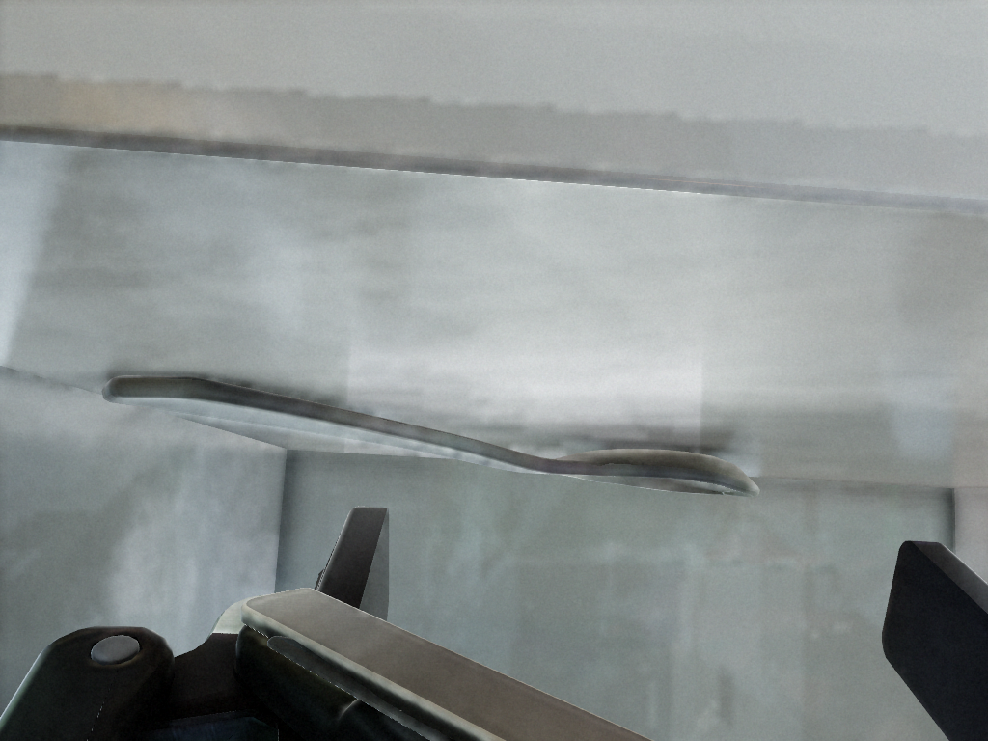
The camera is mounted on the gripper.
**Question:** Relative to the claw's center line in the wrist camera, how far up or down is the spot at (817, 453), in mm? Tell me briefly.
**Answer:** About 11 mm up.

**Question:** Relative to the claw's center line in the wrist camera, how far up or down is the spot at (809, 554), in mm? Tell me briefly.
**Answer:** About 71 mm down.

**Question:** Relative to the claw's center line in the wrist camera, how far up or down is the spot at (914, 456), in mm? Tell me briefly.
**Answer:** About 13 mm up.

**Question:** How far ahead of the fingertips is the spot at (914, 456), measured along the gripper's pointing direction, in mm? Tell me briefly.
**Answer:** Around 8 mm to go.

**Question:** The spot at (809, 554), left or right of the fingertips, and how much, in mm? Answer in a sentence.
**Answer:** I'd say 87 mm to the right.

**Question:** In the photo, does the spot at (817, 453) appear to the left of the hand? (Y/N)
**Answer:** N

**Question:** How far must I push the gripper forward so the fingertips line up with the spot at (817, 453), in mm? Tell me briefly.
**Answer:** Still 15 mm.

**Question:** Camera view: the spot at (914, 456) left or right of the gripper? Tell me briefly.
**Answer:** Right, I think.

